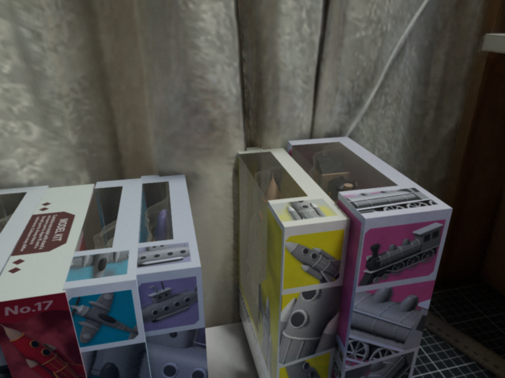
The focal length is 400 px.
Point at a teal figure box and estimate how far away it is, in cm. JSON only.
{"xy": [99, 241], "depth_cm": 26.8}
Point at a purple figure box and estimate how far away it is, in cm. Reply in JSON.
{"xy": [171, 333], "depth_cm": 26.0}
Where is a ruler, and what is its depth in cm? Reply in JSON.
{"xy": [447, 333], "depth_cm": 42.8}
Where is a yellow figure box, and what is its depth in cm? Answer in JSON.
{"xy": [292, 288], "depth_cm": 27.3}
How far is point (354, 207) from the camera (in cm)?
25.5
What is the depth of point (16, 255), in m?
0.255
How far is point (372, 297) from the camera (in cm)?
27.1
